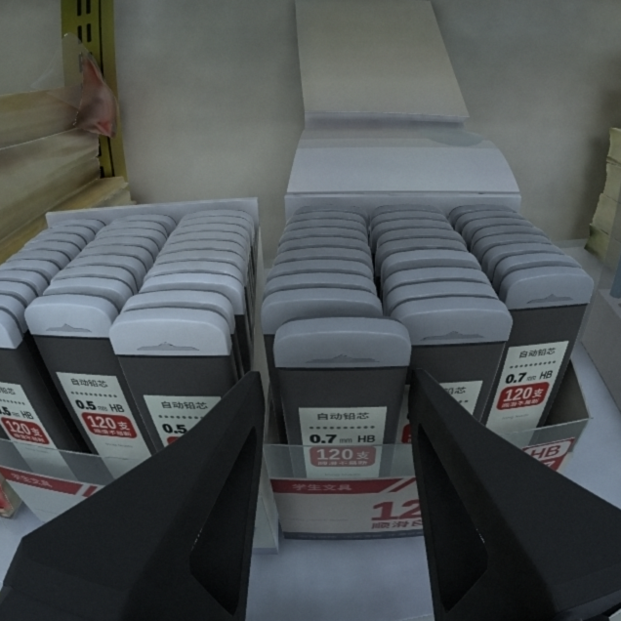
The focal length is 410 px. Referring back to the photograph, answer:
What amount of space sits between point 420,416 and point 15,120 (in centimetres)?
25.7

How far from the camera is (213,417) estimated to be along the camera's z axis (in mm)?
82

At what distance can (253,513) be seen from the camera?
9.6 centimetres

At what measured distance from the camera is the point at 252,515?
95 mm

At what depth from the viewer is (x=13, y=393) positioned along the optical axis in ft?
0.376

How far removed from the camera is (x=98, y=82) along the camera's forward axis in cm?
25.7

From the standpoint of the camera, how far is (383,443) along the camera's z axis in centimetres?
11.9

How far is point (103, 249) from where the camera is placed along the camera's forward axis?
13.8 centimetres

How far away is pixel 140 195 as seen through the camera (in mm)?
355

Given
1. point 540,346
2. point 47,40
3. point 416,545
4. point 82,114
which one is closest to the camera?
point 540,346

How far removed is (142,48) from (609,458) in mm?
443

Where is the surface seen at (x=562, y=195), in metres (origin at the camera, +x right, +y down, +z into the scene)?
(0.274, -0.115, 0.374)

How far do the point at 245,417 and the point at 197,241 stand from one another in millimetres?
74

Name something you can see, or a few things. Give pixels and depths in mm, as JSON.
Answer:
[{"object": "lead tube display", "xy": [359, 124], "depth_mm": 241}, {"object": "pencil lead case", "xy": [5, 384], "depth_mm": 113}, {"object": "grey topped lead case", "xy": [348, 379], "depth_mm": 102}]

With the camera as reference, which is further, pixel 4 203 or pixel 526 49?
pixel 526 49

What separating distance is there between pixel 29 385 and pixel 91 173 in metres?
0.212

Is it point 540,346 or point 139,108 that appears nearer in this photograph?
point 540,346

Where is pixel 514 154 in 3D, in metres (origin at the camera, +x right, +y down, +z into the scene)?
(0.201, -0.148, 0.348)
